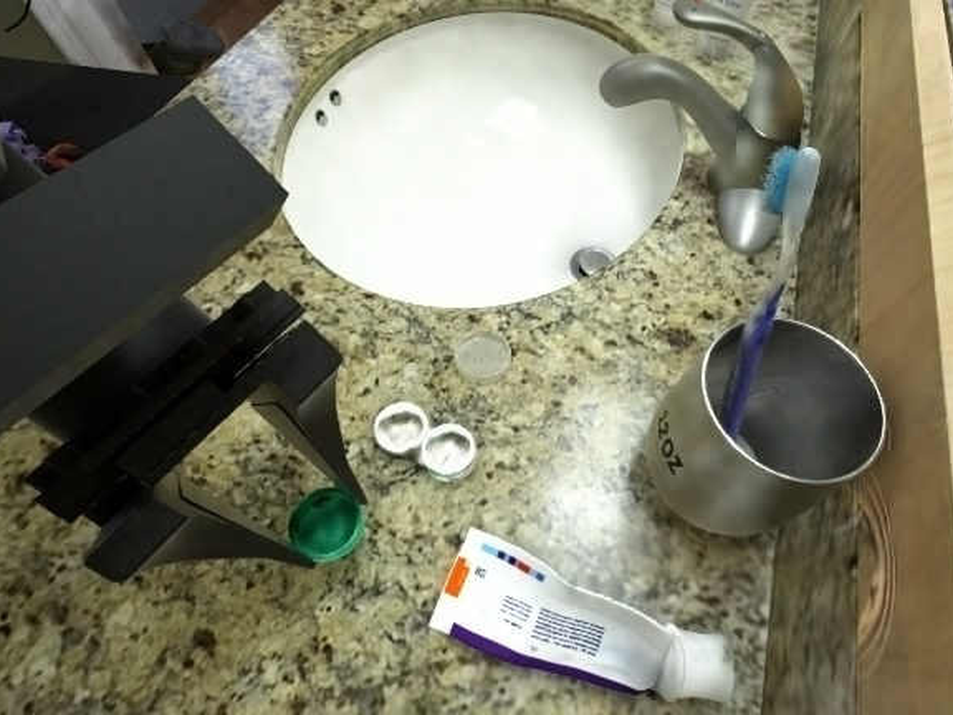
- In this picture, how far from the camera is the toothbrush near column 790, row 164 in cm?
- Depth: 19.1 cm.
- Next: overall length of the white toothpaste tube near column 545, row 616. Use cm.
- It measures roughly 12.3 cm.
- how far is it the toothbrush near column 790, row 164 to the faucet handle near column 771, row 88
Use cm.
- Somewhere around 21.7 cm.
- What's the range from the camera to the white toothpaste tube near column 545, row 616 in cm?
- The white toothpaste tube near column 545, row 616 sits about 26.2 cm away.
